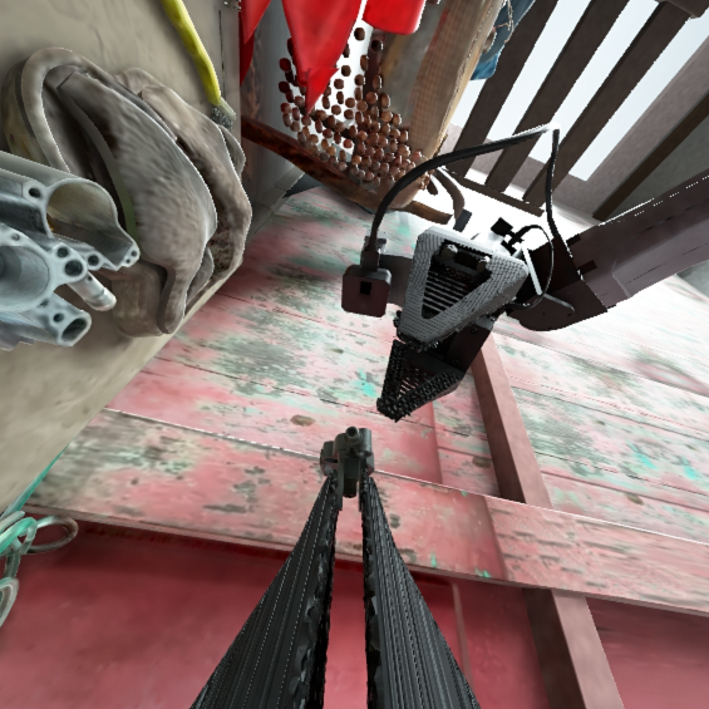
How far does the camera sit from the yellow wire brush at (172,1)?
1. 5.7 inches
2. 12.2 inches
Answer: 1
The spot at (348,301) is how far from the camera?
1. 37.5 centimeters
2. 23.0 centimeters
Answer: 2
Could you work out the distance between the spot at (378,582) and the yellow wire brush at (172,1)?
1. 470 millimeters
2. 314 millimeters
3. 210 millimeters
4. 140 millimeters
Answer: 2
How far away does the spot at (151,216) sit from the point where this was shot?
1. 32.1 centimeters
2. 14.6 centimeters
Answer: 2
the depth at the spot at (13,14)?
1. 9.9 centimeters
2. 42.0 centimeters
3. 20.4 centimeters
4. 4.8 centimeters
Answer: 1
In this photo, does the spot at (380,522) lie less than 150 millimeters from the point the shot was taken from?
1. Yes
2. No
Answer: 1
